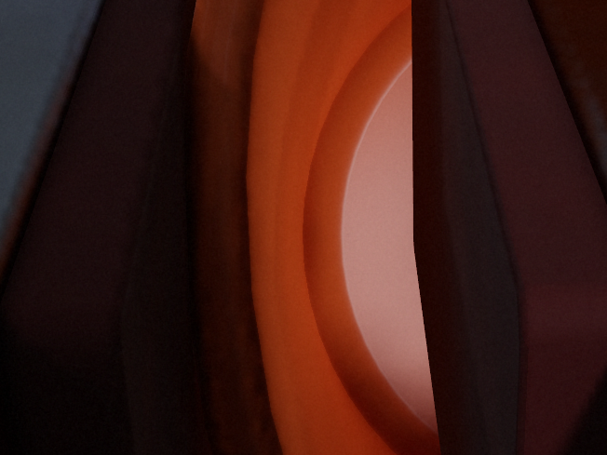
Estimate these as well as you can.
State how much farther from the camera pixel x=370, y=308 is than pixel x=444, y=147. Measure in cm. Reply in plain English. Relative to pixel x=444, y=147, pixel x=370, y=308 is further back by 9.6 cm.
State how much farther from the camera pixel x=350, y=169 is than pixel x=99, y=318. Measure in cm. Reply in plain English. Relative to pixel x=99, y=318, pixel x=350, y=169 is further back by 11.7 cm.
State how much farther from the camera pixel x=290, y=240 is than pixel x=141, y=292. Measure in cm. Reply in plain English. Relative to pixel x=141, y=292, pixel x=290, y=240 is further back by 6.3 cm.
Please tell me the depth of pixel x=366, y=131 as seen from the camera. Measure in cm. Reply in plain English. The scene depth at pixel x=366, y=131 is 15.1 cm.
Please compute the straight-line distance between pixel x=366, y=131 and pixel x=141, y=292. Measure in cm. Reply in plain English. A straight line from pixel x=366, y=131 to pixel x=141, y=292 would be 11.4 cm long.
